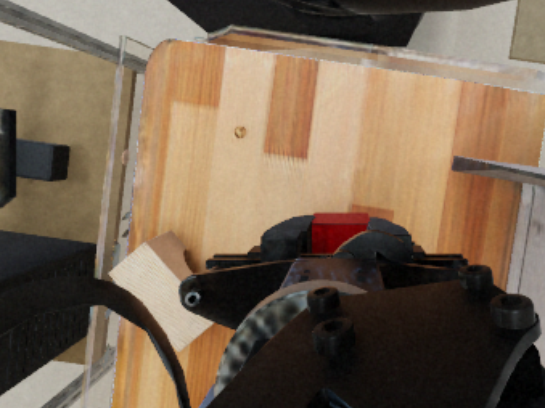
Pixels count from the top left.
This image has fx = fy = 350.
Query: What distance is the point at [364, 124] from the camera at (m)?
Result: Maybe 0.210 m.
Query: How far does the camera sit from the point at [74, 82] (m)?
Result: Looks like 0.661 m.
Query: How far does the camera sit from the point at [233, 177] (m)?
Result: Its depth is about 0.236 m.
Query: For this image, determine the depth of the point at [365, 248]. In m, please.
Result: Estimated at 0.118 m.
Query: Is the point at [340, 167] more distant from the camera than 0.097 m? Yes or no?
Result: Yes
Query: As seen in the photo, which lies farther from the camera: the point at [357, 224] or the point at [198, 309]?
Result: The point at [357, 224], I'd say.
